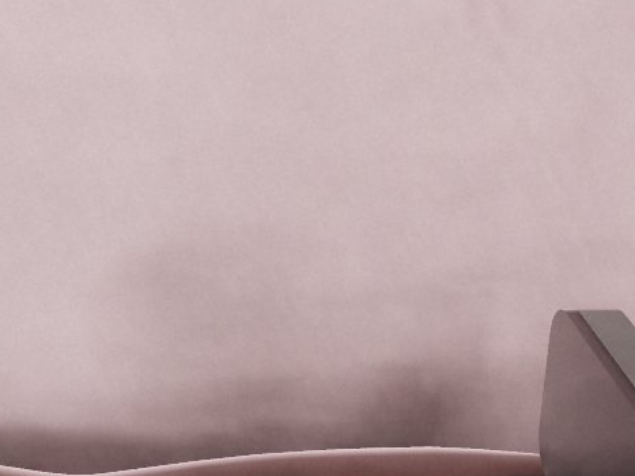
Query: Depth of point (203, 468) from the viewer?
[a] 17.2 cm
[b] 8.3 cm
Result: a
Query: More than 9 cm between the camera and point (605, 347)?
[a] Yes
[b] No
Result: a
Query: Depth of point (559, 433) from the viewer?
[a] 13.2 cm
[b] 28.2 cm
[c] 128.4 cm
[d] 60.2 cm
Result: a
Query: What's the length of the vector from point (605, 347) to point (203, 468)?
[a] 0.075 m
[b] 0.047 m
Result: a
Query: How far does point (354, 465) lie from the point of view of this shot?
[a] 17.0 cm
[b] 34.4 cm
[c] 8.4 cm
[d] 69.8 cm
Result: a
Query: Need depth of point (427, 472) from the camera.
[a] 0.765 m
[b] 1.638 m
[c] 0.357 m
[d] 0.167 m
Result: d
